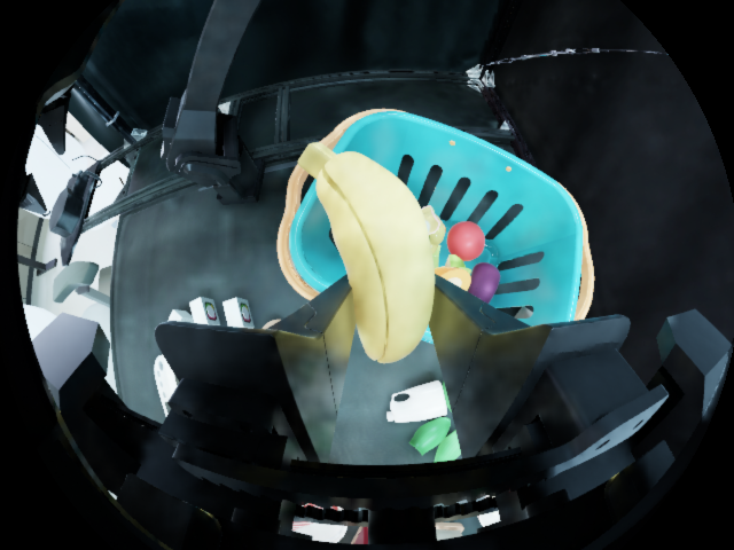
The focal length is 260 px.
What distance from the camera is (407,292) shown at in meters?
0.08

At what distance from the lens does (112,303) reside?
0.960ft

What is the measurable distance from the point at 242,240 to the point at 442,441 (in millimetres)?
365

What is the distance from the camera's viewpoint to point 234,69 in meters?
0.34

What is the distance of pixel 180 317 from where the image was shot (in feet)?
0.85

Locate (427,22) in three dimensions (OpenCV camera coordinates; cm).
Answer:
(9.8, -41.1, 26.6)

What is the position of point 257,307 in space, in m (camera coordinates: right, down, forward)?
(-0.135, 0.040, 0.297)

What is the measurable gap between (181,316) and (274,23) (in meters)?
0.48

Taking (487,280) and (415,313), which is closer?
(415,313)

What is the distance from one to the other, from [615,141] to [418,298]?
332 mm

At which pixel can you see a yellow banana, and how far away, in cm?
(375, 210), 7.1 cm

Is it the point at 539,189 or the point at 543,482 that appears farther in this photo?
the point at 539,189

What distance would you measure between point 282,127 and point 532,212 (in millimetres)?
365

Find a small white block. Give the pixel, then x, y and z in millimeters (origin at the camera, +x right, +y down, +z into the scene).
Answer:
(242, 309), at (-144, 40, 273)

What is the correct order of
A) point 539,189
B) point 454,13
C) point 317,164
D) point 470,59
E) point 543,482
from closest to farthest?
point 543,482
point 317,164
point 539,189
point 454,13
point 470,59

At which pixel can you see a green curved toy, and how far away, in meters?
(430, 437), 0.254 meters

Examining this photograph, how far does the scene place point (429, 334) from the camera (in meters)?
0.16

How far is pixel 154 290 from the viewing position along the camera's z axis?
11.74 inches

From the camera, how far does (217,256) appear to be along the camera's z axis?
0.31 m

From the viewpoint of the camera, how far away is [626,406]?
0.02m
